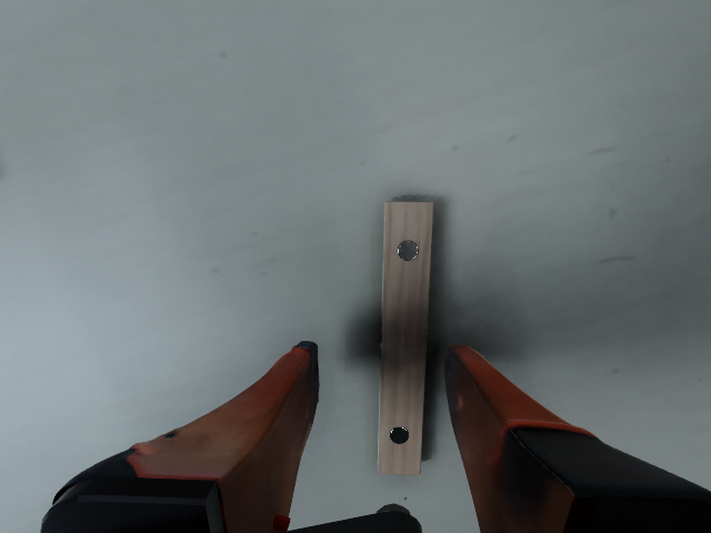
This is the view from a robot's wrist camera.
Input: How far off is the spot at (692, 309) from whoever took this picture? Roughly is fine.
Output: 12 cm.
Input: Which has the lower depth value, the spot at (302, 465) or the spot at (549, 449)?
Output: The spot at (549, 449).
Input: Camera distance of the wooden stick at pixel (409, 323)? Roughly is fine.
Output: 12 cm.
